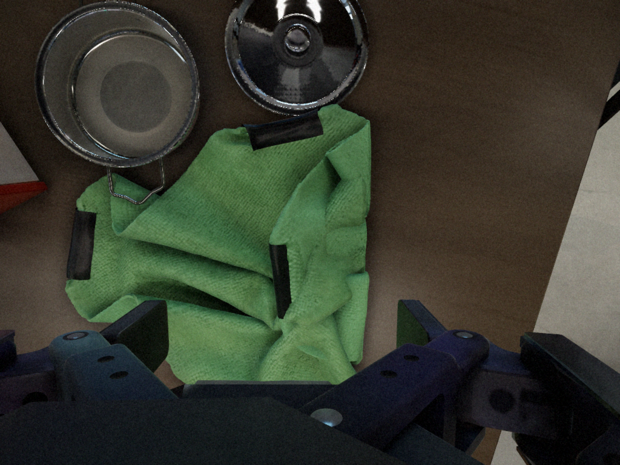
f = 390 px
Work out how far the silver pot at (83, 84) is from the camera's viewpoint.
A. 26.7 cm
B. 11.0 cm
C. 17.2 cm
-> A
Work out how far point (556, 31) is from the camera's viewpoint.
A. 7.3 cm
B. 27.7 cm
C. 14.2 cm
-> B
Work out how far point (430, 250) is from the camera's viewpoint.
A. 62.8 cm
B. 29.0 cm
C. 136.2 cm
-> B
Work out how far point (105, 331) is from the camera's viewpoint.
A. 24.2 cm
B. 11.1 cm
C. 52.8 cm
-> B
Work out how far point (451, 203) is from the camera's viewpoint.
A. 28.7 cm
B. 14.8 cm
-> A
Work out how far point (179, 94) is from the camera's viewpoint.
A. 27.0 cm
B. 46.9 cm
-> A
